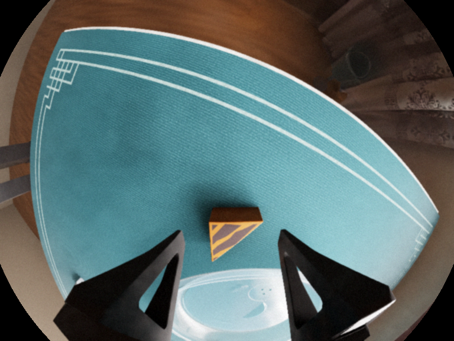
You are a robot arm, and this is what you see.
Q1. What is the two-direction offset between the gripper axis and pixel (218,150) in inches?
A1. left by 0.4 inches, then up by 1.7 inches

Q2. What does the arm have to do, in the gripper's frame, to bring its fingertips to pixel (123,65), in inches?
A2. left by 4.2 inches, then up by 5.1 inches, then forward by 2.9 inches

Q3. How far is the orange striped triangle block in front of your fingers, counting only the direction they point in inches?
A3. 0.8 inches

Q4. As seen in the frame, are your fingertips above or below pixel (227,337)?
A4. above

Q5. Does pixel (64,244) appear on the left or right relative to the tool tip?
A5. left

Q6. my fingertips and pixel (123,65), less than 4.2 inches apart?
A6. no

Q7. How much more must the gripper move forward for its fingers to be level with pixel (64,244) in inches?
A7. 1.2 inches

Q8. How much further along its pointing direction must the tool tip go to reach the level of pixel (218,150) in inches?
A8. 2.2 inches

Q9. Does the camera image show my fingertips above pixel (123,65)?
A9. no

